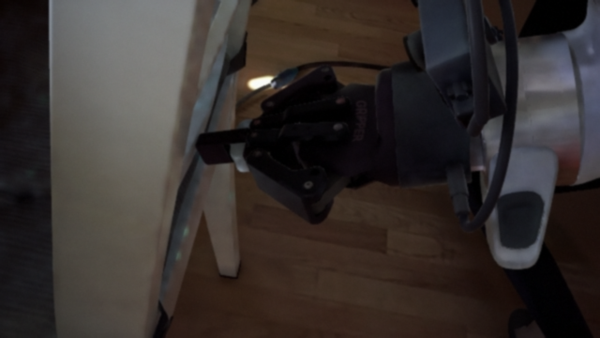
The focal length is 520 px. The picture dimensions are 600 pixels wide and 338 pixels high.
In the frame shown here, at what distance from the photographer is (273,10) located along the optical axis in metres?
1.438

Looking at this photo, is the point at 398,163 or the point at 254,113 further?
the point at 254,113

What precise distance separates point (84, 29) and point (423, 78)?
0.197 metres

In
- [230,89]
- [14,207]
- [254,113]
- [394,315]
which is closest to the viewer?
[14,207]

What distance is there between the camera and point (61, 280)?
0.241 meters

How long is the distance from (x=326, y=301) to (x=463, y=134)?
639 millimetres

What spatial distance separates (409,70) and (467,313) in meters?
0.703

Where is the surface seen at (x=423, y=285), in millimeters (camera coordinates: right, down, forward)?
(217, 206, 912)

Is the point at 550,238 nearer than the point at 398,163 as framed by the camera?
No

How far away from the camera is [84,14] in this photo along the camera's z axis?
13.2 cm

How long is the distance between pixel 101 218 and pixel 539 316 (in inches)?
27.98

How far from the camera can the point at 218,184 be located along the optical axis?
697 mm

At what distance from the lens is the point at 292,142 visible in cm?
32.3

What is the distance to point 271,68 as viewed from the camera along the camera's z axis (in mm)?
1268

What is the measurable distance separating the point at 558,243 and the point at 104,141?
1.029 meters

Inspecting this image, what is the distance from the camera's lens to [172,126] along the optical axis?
0.159m

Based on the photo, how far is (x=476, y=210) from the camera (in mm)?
867

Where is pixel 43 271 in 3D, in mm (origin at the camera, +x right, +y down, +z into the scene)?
(-162, 65, 326)

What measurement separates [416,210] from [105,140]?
35.85 inches

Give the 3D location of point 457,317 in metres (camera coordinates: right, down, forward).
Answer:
(0.268, 0.252, 0.879)

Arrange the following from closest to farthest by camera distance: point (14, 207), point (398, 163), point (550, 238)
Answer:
point (398, 163), point (14, 207), point (550, 238)

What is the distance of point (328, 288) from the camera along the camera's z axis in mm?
886
